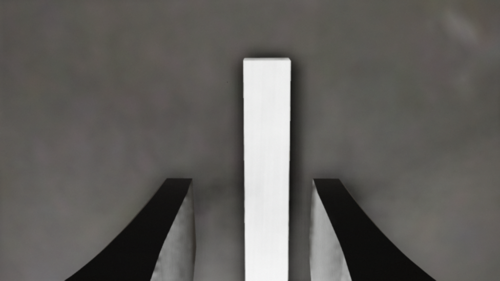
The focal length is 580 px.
The gripper's vertical error to the surface at (x=402, y=3), expressed in its own frame, is 4.4 centimetres up.
For the fingers to point right at the surface at (x=177, y=30), the wrist-cam view says move up.
To line up with the surface at (x=177, y=30), the gripper must shift left.
The gripper's vertical error to the surface at (x=251, y=72), expressed in its own frame, is 3.0 centimetres up.
The left/right gap between the gripper fingers and the surface at (x=402, y=3) measures 3.5 centimetres right.
Moving straight along its axis, the tool tip reaches the level of the surface at (x=177, y=30) after 2.2 centimetres.
From where the picture was taken, the surface at (x=251, y=72) is about 13.4 centimetres away.
